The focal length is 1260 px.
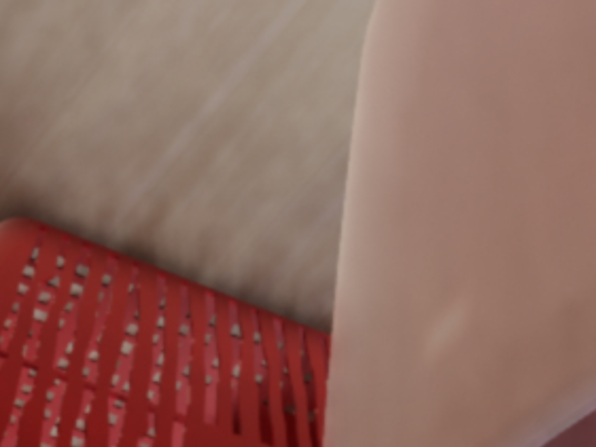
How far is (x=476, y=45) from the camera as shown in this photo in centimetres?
10.0

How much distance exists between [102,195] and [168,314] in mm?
41

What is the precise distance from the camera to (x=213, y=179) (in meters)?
0.360

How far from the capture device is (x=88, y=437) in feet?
0.911

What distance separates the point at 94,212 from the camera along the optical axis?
1.207 ft

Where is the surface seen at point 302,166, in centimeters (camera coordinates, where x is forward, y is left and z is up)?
(35.7, -0.1, 1.6)

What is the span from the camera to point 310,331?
0.384m

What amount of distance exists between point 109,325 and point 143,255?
48 mm

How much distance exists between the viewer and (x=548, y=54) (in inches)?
3.49

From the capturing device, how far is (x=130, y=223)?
1.212ft

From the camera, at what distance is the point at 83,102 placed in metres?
0.349

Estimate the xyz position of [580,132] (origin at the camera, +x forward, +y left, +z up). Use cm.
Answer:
(7.7, -1.8, 0.6)

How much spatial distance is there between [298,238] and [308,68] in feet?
0.179

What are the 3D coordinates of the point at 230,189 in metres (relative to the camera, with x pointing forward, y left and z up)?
(0.362, 0.019, 0.010)

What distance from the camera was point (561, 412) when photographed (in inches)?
2.41
